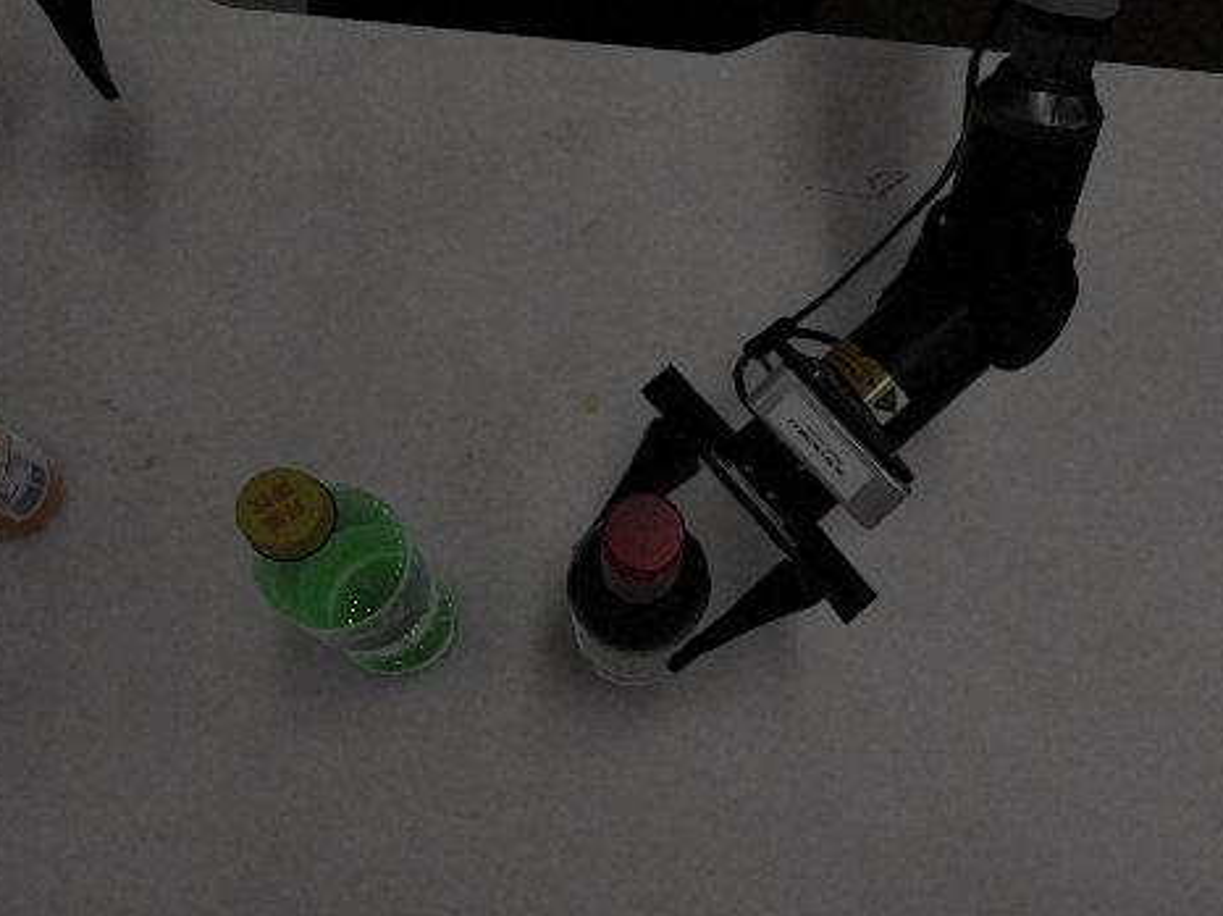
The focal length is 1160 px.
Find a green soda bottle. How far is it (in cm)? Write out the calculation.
Position in the image: (350, 589)
Endpoints: (311, 635), (409, 533)
Size in the image = √((409 - 311)² + (635 - 533)²) = 141 px
Real size ≈ 5.8 cm
Distance from the camera = focal length × real size / size in the image = 1160 × 5.8 / 141 = 47.7 cm
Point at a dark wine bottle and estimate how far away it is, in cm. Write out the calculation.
Position in the image: (610, 623)
Endpoints: (567, 598), (705, 611)
Size in the image = √((705 - 567)² + (611 - 598)²) = 139 px
Real size ≈ 5.7 cm
Distance from the camera = focal length × real size / size in the image = 1160 × 5.7 / 139 = 47.6 cm
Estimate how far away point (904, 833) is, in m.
0.640
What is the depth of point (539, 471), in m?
0.675
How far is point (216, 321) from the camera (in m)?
0.677
